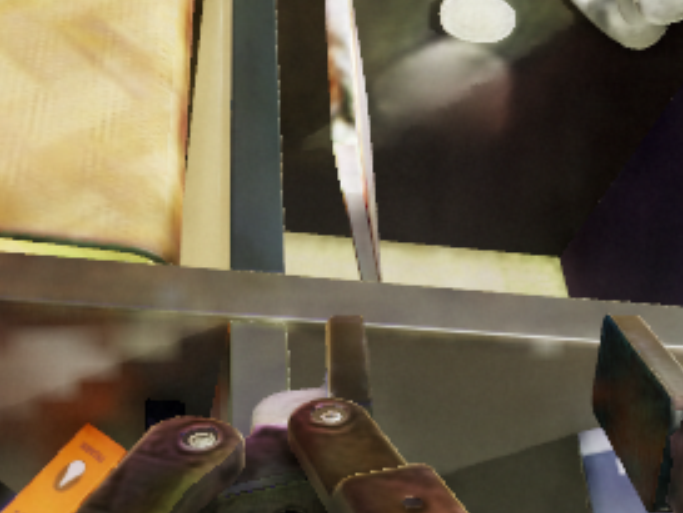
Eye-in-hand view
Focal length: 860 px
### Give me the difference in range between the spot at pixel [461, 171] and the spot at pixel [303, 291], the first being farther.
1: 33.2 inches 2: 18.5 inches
2

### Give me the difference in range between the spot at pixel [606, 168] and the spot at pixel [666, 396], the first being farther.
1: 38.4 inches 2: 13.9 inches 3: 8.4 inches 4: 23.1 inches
4

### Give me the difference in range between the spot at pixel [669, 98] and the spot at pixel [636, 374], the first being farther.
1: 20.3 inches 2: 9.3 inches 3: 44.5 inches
1

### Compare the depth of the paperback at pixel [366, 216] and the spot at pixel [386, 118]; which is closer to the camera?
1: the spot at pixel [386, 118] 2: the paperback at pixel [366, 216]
2

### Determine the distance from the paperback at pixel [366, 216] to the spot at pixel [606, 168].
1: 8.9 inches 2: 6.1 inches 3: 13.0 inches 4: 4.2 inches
3

